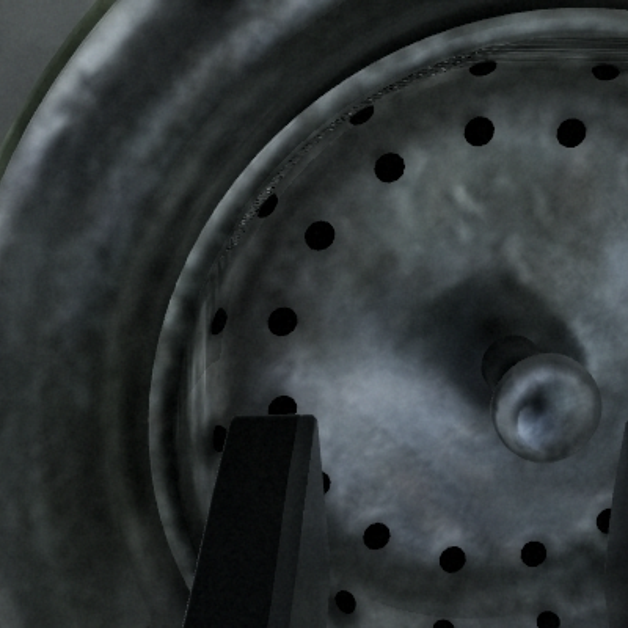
**how far do I still have to push forward to be even with pixel <471, 310>
Answer in inches. Just the number.**
1.2

**Pixel <208, 145>, relative to the gripper: left side or right side?**
left

**Determine the axial distance between the fingertips and pixel <208, 145>. Answer in inches. Just the number.**
0.6

